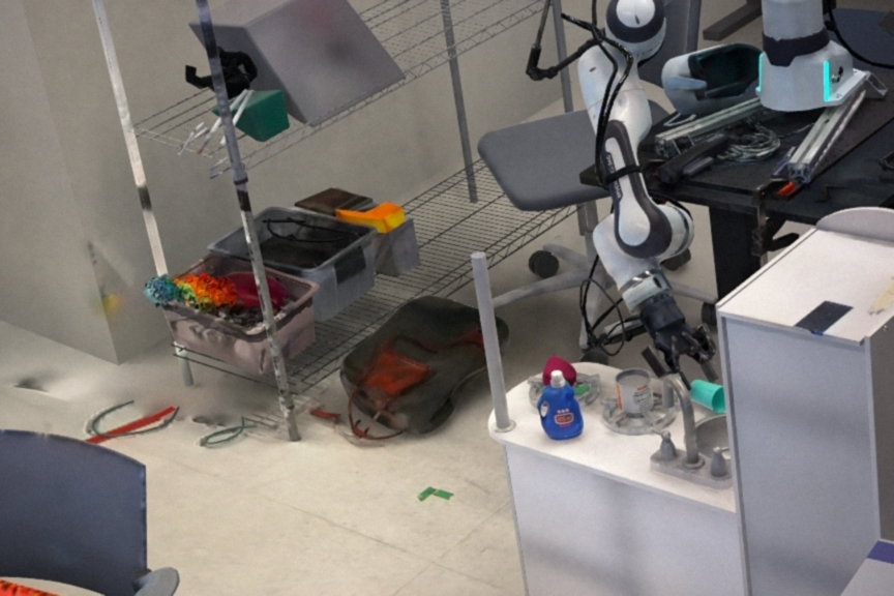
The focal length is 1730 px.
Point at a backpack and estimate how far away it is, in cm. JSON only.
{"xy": [408, 354], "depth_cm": 415.0}
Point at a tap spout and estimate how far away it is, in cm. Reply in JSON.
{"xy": [666, 387], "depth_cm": 292.3}
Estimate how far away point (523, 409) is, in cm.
320.4
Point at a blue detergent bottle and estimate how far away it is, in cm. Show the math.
Position in the image: (566, 410)
Edge pixels: (540, 416), (579, 406)
Span in the image = sqrt((579 - 540)**2 + (416 - 406)**2) = 40 px
Actual span ~ 7.4 cm
Distance from the camera = focal length * actual span / span in the image = 1730 * 7.4 / 40 = 320.1 cm
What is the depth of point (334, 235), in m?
4.493
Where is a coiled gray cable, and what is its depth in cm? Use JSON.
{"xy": [773, 141], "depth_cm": 325.6}
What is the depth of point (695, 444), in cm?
289.1
